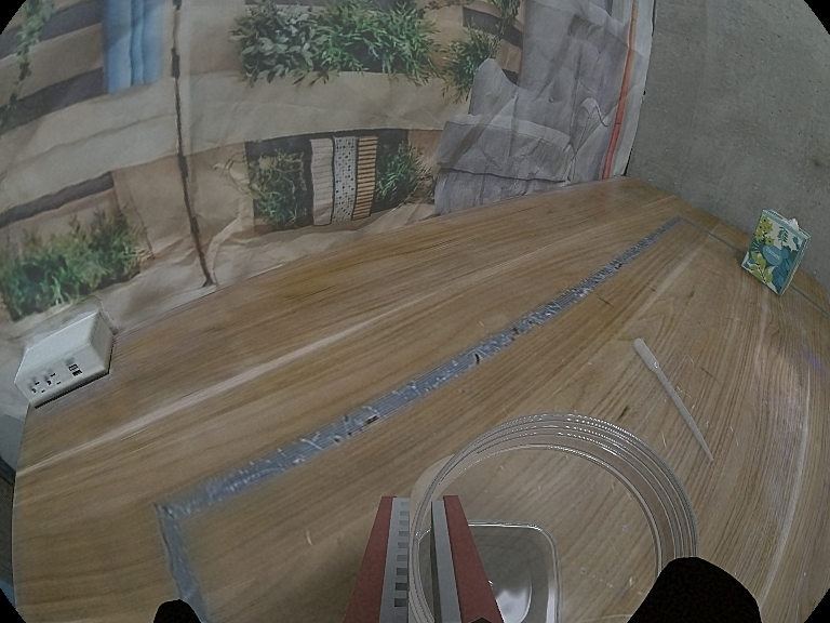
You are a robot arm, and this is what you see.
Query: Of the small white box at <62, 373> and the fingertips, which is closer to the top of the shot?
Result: the small white box at <62, 373>
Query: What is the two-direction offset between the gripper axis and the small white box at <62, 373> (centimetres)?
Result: 39.5 to the left, then 1.6 down
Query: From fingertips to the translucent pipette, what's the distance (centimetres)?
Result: 32.0
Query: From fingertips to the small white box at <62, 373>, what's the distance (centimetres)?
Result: 42.5
